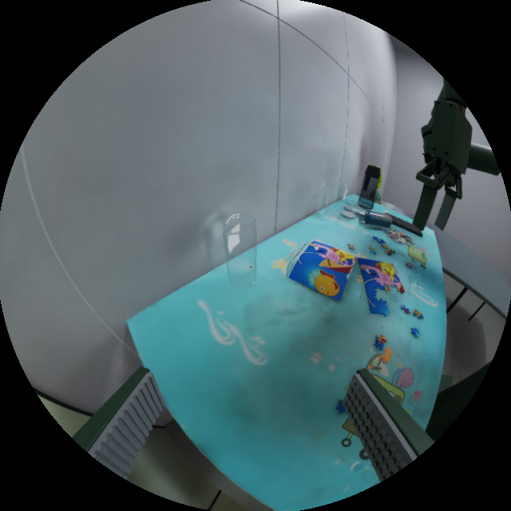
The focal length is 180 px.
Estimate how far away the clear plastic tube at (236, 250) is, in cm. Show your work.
Real span ≈ 4.5 cm
Opposite edges: (224, 250), (256, 250)
Apparent span = 256 - 224 = 32 px
Distance from the camera = focal length × real span / apparent span = 180 × 4.5 / 32 = 25.3 cm
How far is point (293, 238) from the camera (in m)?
0.418
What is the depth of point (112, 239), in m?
0.175
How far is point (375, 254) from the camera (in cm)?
36.5
